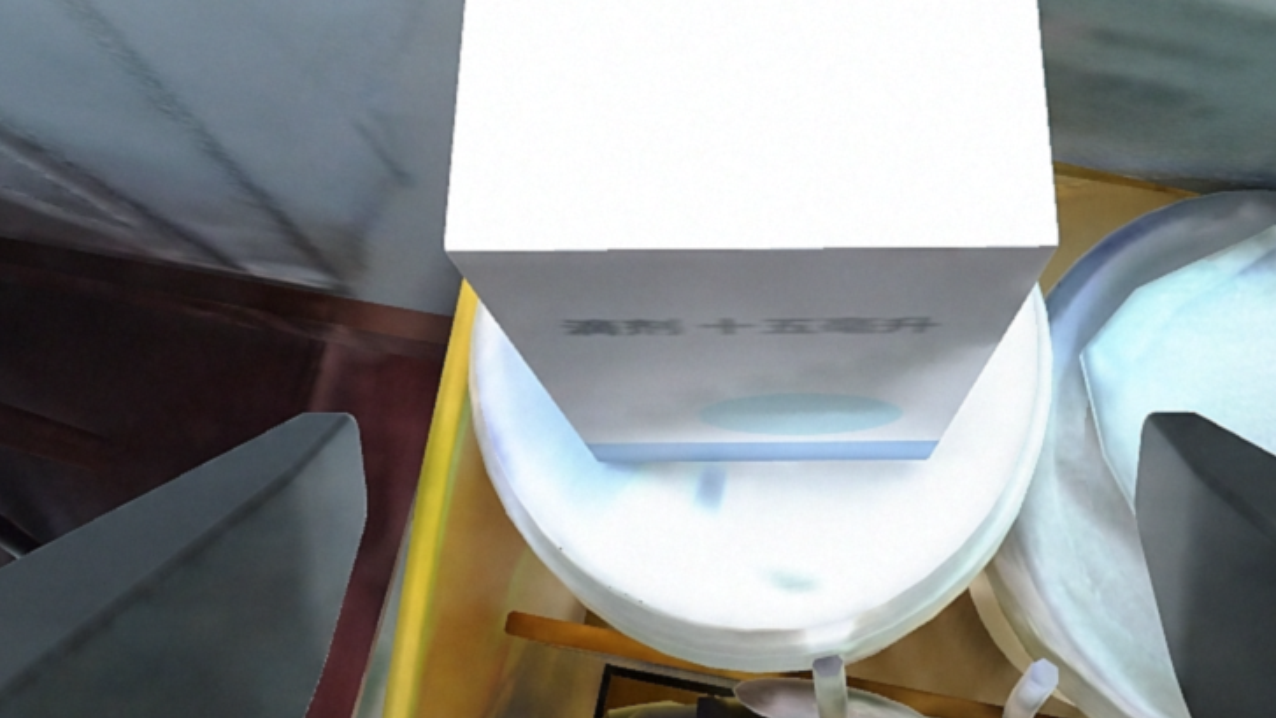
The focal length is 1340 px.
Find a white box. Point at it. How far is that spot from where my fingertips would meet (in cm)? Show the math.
Where the fingertips would meet: at (750, 470), depth ≈ 11.4 cm
White box: at (802, 301), depth ≈ 10.6 cm
Ahead = object depth - fingertip depth = 10.6 - 11.4 = -0.8 cm
Right of the fingertips ≈ 0.4 cm
Down from the fingertips ≈ -1.5 cm
Distance = √(ahead² + right² + down²) = √((-0.8)² + 0.4² + (-1.5)²) = 1.7 cm
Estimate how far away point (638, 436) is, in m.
0.158
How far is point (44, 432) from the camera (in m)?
1.053
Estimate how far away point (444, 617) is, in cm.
20.3
